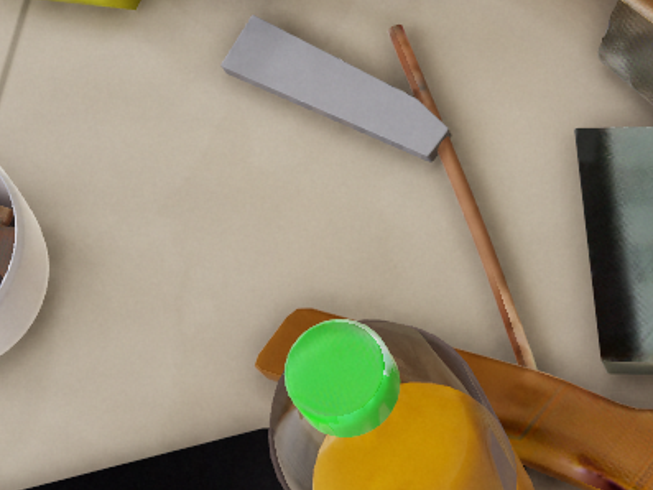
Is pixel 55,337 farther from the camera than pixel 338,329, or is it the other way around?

pixel 55,337

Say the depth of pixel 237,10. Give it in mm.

1032

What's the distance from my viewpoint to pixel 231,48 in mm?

1028

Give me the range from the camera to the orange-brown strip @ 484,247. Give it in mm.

979

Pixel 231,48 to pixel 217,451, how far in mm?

156

